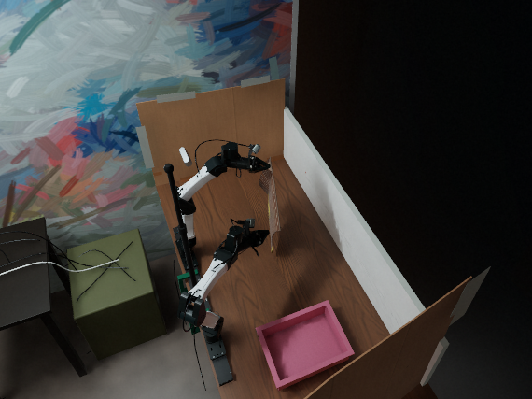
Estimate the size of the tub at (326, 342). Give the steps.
Real size ~ 36.4 cm
Opposite edges: (266, 359), (341, 326)
Size in pixels = sqrt((341 - 266)**2 + (359 - 326)**2) = 82 px
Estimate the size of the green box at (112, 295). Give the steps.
Real size ~ 67.8 cm
Opposite edges: (96, 240), (128, 349)
Size in pixels = sqrt((128 - 96)**2 + (349 - 240)**2) = 114 px
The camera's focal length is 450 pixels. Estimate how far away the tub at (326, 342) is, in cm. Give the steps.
Depth = focal length * real size / size in pixels = 450 * 36.4 / 82 = 199.8 cm
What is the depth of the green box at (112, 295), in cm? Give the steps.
Depth = focal length * real size / size in pixels = 450 * 67.8 / 114 = 267.6 cm
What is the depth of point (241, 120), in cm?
272.3
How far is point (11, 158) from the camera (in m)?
2.257
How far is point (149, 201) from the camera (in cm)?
285.0
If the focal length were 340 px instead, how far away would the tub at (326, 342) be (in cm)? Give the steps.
Depth = focal length * real size / size in pixels = 340 * 36.4 / 82 = 150.9 cm
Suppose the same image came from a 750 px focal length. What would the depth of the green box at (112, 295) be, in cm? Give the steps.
Depth = focal length * real size / size in pixels = 750 * 67.8 / 114 = 446.1 cm
